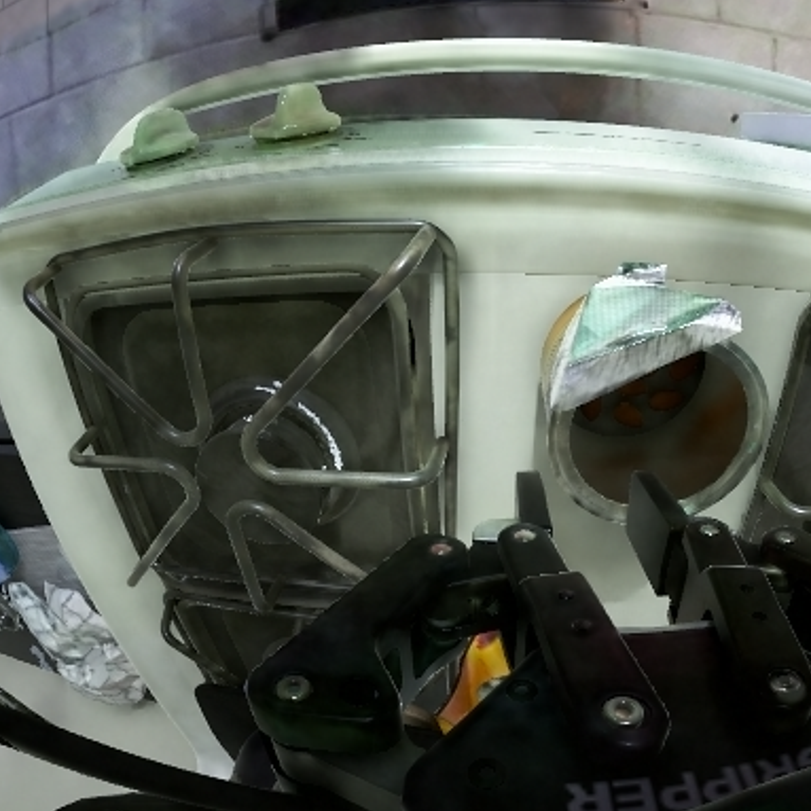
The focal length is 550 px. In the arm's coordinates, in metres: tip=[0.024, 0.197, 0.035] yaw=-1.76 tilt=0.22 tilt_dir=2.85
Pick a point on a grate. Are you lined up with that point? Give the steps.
Grate: pixel (449, 263)
Spot straight below the gripper: (553, 370)
Error right in the image ≈ -0.047 m
Error up in the image ≈ 0.049 m
Image right, in the arm's axes = (cos(yaw), sin(yaw)) = (cos(-1.76), sin(-1.76)) = (-0.188, -0.982)
Image up, in the arm's axes = (-sin(yaw), cos(yaw)) = (0.982, -0.188)
Move = error right * image right + error up * image up = -0.047 * (-0.188, -0.982) + 0.049 * (0.982, -0.188) = (0.057, 0.037) m
New position = tip + move = (0.024, 0.197) + (0.057, 0.037) = (0.081, 0.234) m
Length of the move = sqrt(0.057^2 + 0.037^2) = 0.068 m
Lined up (within 0.02 m)? 0.068 >= 0.02, so no
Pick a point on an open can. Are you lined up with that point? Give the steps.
Open can: pixel (598, 469)
Spot straight below the gripper: (553, 370)
Error right in the image ≈ 0.020 m
Error up in the image ≈ -0.032 m
Image right, in the arm's axes = (cos(yaw), sin(yaw)) = (cos(-1.76), sin(-1.76)) = (-0.188, -0.982)
Image up, in the arm's axes = (-sin(yaw), cos(yaw)) = (0.982, -0.188)
Move = error right * image right + error up * image up = 0.020 * (-0.188, -0.982) + (-0.032) * (0.982, -0.188) = (-0.035, -0.014) m
New position = tip + move = (0.024, 0.197) + (-0.035, -0.014) = (-0.011, 0.183) m
Length of the move = sqrt((-0.035)^2 + (-0.014)^2) = 0.038 m
Lined up (within 0.02 m)? 0.038 >= 0.02, so no
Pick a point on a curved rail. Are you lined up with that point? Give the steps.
Curved rail: pixel (390, 66)
Spot straight below the gripper: (553, 370)
Error right in the image ≈ -0.097 m
Error up in the image ≈ 0.149 m
Image right, in the arm's axes = (cos(yaw), sin(yaw)) = (cos(-1.76), sin(-1.76)) = (-0.188, -0.982)
Image up, in the arm's axes = (-sin(yaw), cos(yaw)) = (0.982, -0.188)
Move = error right * image right + error up * image up = -0.097 * (-0.188, -0.982) + 0.149 * (0.982, -0.188) = (0.165, 0.067) m
New position = tip + move = (0.024, 0.197) + (0.165, 0.067) = (0.189, 0.264) m
Length of the move = sqrt(0.165^2 + 0.067^2) = 0.178 m
Lined up (within 0.02 m)? 0.178 >= 0.02, so no
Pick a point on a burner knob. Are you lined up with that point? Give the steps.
Burner knob: pixel (172, 132)
Spot straight below the gripper: (553, 370)
Error right in the image ≈ -0.215 m
Error up in the image ≈ 0.118 m
Image right, in the arm's axes = (cos(yaw), sin(yaw)) = (cos(-1.76), sin(-1.76)) = (-0.188, -0.982)
Image up, in the arm's axes = (-sin(yaw), cos(yaw)) = (0.982, -0.188)
Move = error right * image right + error up * image up = -0.215 * (-0.188, -0.982) + 0.118 * (0.982, -0.188) = (0.156, 0.189) m
New position = tip + move = (0.024, 0.197) + (0.156, 0.189) = (0.180, 0.386) m
Length of the move = sqrt(0.156^2 + 0.189^2) = 0.245 m
Lined up (within 0.02 m)? 0.245 >= 0.02, so no
